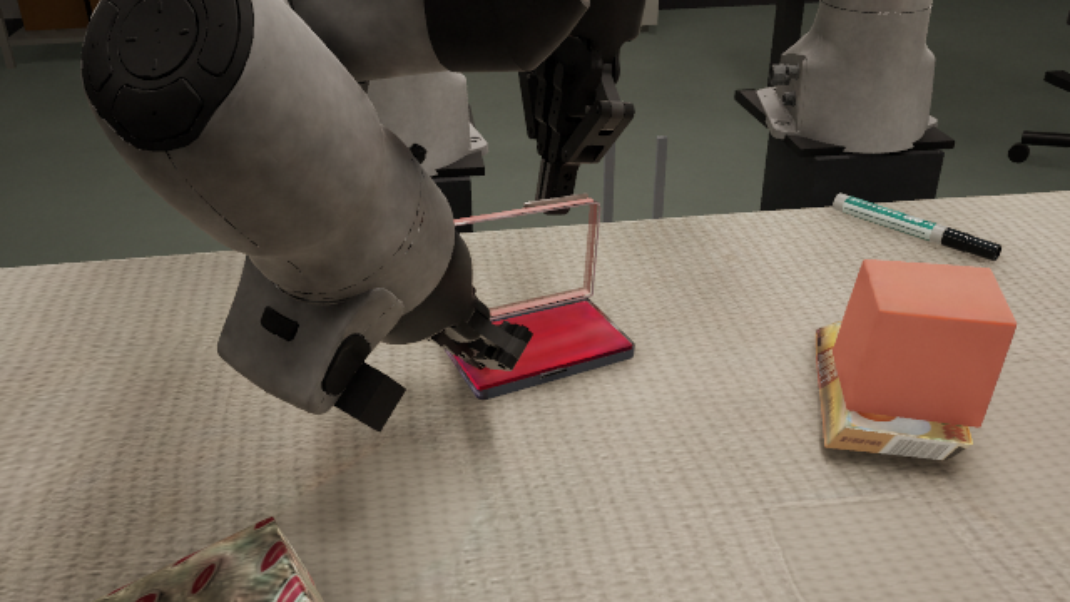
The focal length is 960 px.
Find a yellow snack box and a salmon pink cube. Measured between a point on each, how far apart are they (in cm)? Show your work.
Yellow snack box: at (870, 428), depth ≈ 55.3 cm
Salmon pink cube: at (915, 323), depth ≈ 53.4 cm
Gap across the image ≈ 6.4 cm
Depth gap = 55.3 - 53.4 = 1.9 cm
Distance = √(gap across the image² + depth gap²) = √(6.4² + 1.9²) = 6.7 cm
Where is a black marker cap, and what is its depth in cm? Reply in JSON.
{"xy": [952, 238], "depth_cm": 80.0}
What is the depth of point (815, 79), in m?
1.00
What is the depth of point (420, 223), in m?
0.43
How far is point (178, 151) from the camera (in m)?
0.33
